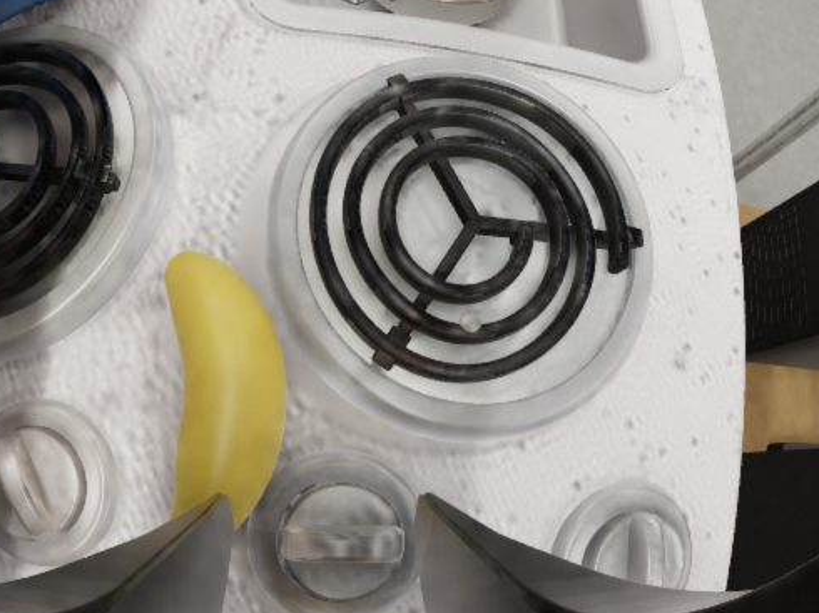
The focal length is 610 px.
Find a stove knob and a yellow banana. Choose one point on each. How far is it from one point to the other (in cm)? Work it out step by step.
Stove knob: pixel (346, 516), depth ≈ 16.5 cm
Yellow banana: pixel (224, 354), depth ≈ 15.4 cm
Offset across the image ≈ 5.6 cm
Depth offset = 16.5 − 15.4 = 1.1 cm
Straight-line distance = √(offset across the image² + depth offset²) = √(5.6² + 1.1²) = 5.7 cm
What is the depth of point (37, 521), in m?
0.156
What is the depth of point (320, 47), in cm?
20.7
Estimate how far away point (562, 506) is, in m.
0.177
